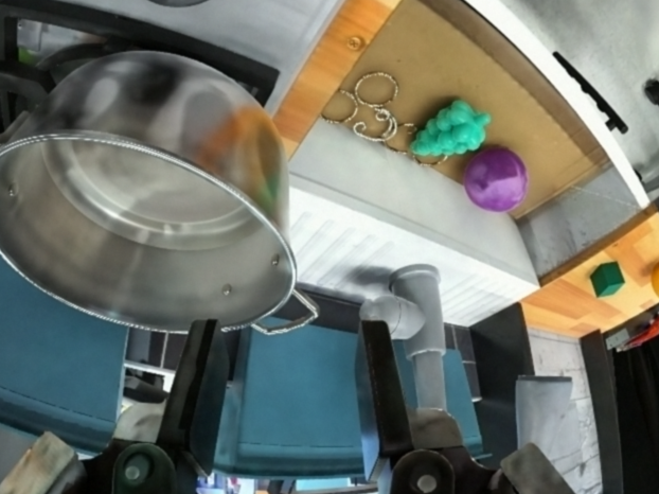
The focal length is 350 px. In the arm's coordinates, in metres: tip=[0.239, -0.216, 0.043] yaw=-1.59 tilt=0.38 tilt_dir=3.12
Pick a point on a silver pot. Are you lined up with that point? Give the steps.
Silver pot: at (164, 176)
Spot straight below the gripper: (298, 91)
Error right in the picture ≈ -0.067 m
Error up in the picture ≈ -0.023 m
Picture right, in the arm's axes = (cos(yaw), sin(yaw)) = (cos(-1.59), sin(-1.59)) = (-0.019, -1.000)
Picture up, in the arm's axes = (-sin(yaw), cos(yaw)) = (1.000, -0.019)
Move = error right × picture right + error up × picture up = -0.067 × (-0.019, -1.000) + (-0.023) × (1.000, -0.019) = (-0.022, 0.067) m
Target = tip + move = (0.239, -0.216) + (-0.022, 0.067) = (0.217, -0.149) m
Distance to move = √((-0.022)² + 0.067²) = 0.071 m
Lined up (within 0.02 m)? 0.071 ≥ 0.02, so no
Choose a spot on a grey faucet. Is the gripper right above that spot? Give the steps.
Grey faucet: at (421, 280)
Spot straight below the gripper: (298, 91)
Error right in the picture ≈ 0.101 m
Error up in the picture ≈ -0.164 m
Picture right, in the arm's axes = (cos(yaw), sin(yaw)) = (cos(-1.59), sin(-1.59)) = (-0.019, -1.000)
Picture up, in the arm's axes = (-sin(yaw), cos(yaw)) = (1.000, -0.019)
Move = error right × picture right + error up × picture up = 0.101 × (-0.019, -1.000) + (-0.164) × (1.000, -0.019) = (-0.166, -0.098) m
Target = tip + move = (0.239, -0.216) + (-0.166, -0.098) = (0.073, -0.314) m
Distance to move = √((-0.166)² + (-0.098)²) = 0.193 m
Lined up (within 0.02 m)? 0.193 ≥ 0.02, so no
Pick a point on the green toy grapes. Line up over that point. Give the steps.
Green toy grapes: at (464, 130)
Spot straight below the gripper: (298, 91)
Error right in the picture ≈ 0.124 m
Error up in the picture ≈ -0.059 m
Picture right, in the arm's axes = (cos(yaw), sin(yaw)) = (cos(-1.59), sin(-1.59)) = (-0.019, -1.000)
Picture up, in the arm's axes = (-sin(yaw), cos(yaw)) = (1.000, -0.019)
Move = error right × picture right + error up × picture up = 0.124 × (-0.019, -1.000) + (-0.059) × (1.000, -0.019) = (-0.061, -0.123) m
Target = tip + move = (0.239, -0.216) + (-0.061, -0.123) = (0.178, -0.339) m
Distance to move = √((-0.061)² + (-0.123)²) = 0.137 m
Lined up already (within 0.02 m)? 0.137 ≥ 0.02, so no
